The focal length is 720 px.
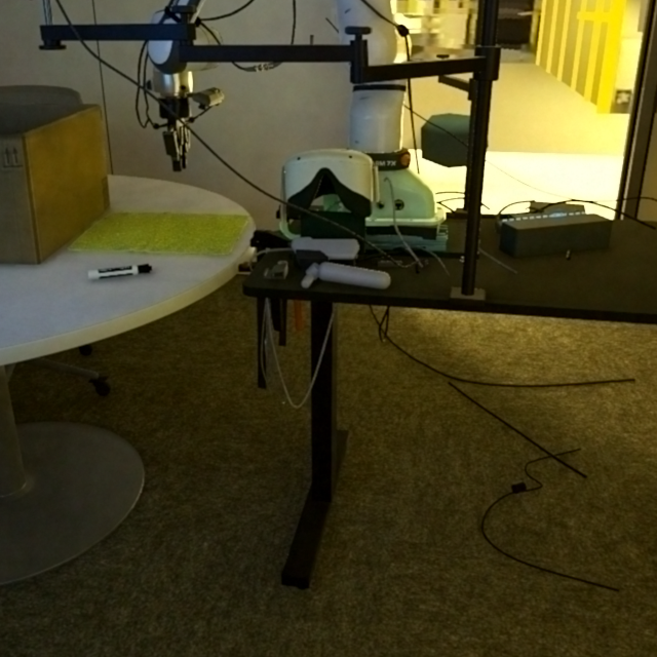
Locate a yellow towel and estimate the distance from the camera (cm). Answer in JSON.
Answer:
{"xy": [187, 232], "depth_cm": 167.9}

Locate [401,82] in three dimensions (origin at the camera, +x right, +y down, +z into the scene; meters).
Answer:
(0.148, -0.496, 1.449)

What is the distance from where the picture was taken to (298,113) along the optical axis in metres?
3.18

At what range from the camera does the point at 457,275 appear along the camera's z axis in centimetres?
137.8

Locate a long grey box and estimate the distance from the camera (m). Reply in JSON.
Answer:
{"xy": [577, 233], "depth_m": 1.491}

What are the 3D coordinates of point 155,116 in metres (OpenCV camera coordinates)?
(-0.791, -0.970, 3.286)

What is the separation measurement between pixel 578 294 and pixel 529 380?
1318 mm

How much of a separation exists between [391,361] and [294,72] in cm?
135.6

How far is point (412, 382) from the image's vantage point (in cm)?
254.4

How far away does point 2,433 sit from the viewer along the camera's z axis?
1.84 m

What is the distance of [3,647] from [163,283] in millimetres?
825

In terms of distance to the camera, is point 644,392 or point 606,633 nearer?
point 606,633

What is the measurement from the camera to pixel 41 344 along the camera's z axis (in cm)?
115.6

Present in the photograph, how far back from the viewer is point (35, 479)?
1.98 m

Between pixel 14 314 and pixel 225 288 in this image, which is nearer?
pixel 14 314

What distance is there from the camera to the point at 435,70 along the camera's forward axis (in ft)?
3.30

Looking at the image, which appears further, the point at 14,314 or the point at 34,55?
the point at 34,55

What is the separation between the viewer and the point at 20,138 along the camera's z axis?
1.38 m

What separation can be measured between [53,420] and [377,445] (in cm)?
102.7
